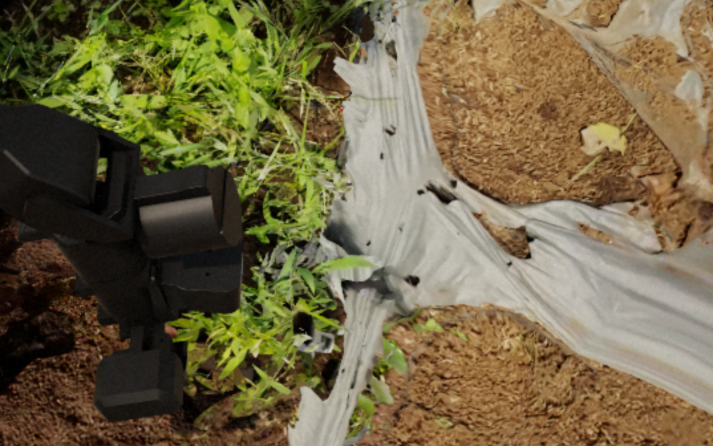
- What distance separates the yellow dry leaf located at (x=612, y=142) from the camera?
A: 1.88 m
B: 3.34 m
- A
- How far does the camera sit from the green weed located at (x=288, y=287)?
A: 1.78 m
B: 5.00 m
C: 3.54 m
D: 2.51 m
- A
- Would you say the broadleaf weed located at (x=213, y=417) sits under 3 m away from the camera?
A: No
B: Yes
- B
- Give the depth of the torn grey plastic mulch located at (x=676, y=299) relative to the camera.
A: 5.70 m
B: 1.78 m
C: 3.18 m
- B
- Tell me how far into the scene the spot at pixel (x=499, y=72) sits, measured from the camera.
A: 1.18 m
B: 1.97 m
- B
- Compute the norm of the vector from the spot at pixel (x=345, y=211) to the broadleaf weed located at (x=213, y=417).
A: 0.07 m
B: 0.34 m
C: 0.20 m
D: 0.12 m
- C
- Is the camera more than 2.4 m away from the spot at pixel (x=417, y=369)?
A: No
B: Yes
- A
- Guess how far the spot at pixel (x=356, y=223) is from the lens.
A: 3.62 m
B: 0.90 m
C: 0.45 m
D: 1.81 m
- D
